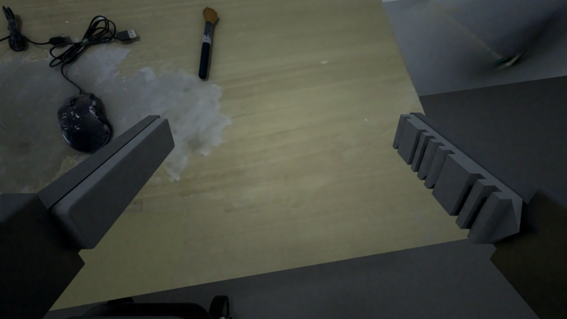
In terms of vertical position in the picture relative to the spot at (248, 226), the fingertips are further up.
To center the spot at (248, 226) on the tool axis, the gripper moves 5.0 cm left and 23.4 cm down.
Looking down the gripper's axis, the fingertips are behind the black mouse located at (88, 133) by 25.5 cm.
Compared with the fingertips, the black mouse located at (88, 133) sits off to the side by 29.1 cm left.
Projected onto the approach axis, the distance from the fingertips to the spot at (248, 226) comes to 17.5 cm.
